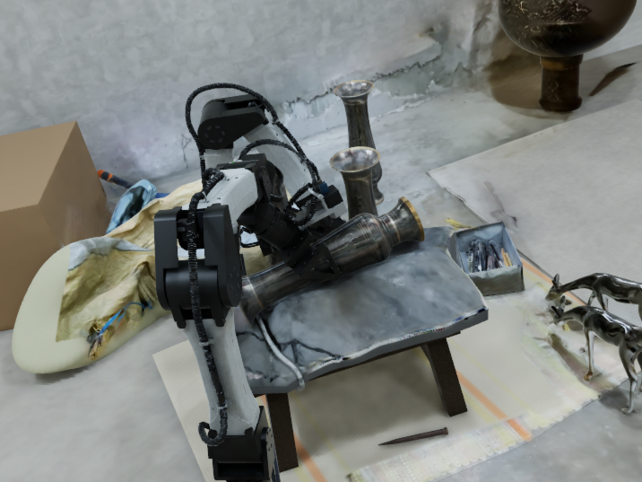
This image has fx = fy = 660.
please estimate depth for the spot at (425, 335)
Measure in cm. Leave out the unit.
110.4

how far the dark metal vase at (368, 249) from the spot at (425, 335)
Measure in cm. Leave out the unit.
17.1

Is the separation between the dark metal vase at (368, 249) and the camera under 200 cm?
Yep

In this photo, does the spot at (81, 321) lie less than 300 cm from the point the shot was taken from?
Yep

